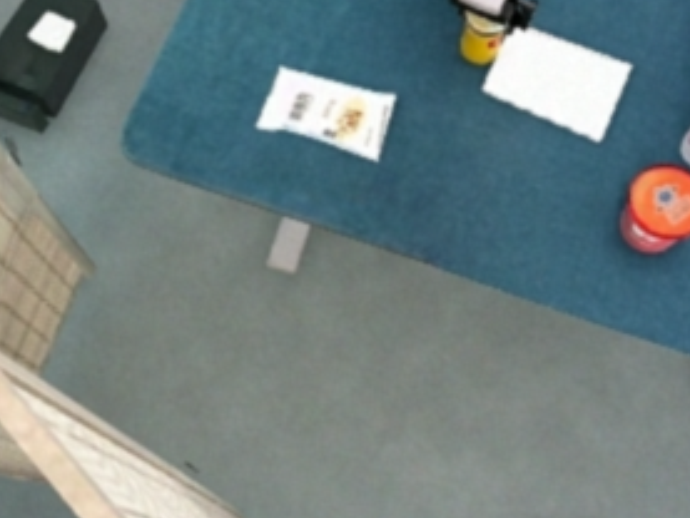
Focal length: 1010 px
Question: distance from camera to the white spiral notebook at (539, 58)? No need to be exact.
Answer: 6 feet

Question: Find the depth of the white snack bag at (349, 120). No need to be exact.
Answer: 5 feet

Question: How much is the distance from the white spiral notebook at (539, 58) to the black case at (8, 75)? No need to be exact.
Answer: 4 feet

